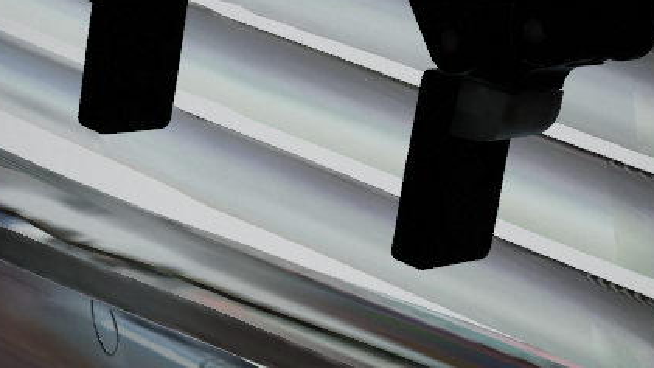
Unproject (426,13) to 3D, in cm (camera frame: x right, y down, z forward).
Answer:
(1.8, -3.1, 39.0)

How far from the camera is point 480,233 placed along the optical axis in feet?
1.350

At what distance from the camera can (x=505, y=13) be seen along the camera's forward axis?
0.385 meters

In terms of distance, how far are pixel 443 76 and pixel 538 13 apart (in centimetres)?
2.7

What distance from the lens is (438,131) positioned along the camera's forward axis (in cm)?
39.4

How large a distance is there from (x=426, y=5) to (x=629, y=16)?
0.121 ft

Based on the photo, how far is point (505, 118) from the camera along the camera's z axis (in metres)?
0.387

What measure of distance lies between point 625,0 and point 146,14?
12.2 centimetres

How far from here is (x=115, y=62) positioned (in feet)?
1.502

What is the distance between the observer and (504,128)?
0.388 m

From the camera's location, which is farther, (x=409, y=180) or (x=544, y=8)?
(x=409, y=180)

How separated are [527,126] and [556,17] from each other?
0.029 meters

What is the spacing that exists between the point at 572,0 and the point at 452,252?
0.061 m

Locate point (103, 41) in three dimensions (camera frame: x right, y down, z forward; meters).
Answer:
(-0.047, -0.030, 0.455)

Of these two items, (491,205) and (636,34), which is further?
(491,205)

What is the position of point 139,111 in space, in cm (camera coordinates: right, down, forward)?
(-4.0, -1.6, 46.7)

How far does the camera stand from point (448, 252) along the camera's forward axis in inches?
15.97

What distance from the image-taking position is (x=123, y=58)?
0.459m

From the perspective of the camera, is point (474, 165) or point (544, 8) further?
point (474, 165)

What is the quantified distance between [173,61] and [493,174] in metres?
0.092

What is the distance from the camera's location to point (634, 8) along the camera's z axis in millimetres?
381
